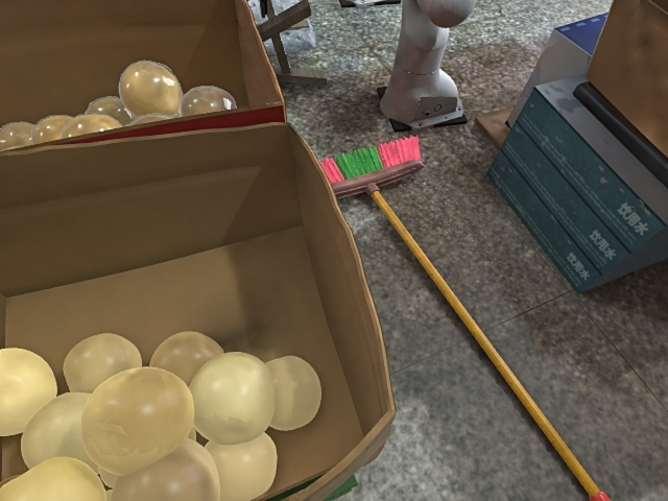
> I want to know how far the pale yellow fruit at (153, 412) is from point (120, 326).
(A) 431 mm
(B) 224 mm
(C) 116 mm
B
> From where the camera stands, is the small wooden stool at (273, 27) or point (230, 296) closer?
(A) point (230, 296)
(B) the small wooden stool at (273, 27)
A
> Tell me the distance from the viewpoint to the pale yellow fruit at (153, 412).
(A) 527 mm
(B) 212 mm
(C) 831 mm
(D) 334 mm
D
> How far apart are the broom at (362, 168) and the teal cartons at (581, 229) in real space, point to point?
(A) 464 mm
(B) 262 mm
(C) 148 mm
(D) 823 mm
A
> Give the depth of point (132, 301) relative to the camera.
(A) 539 mm
(B) 327 mm
(C) 889 mm
(D) 1467 mm
A
> Does the camera see the teal cartons at (581, 229) at a greater distance than point (120, 326)?
(A) Yes
(B) No
A
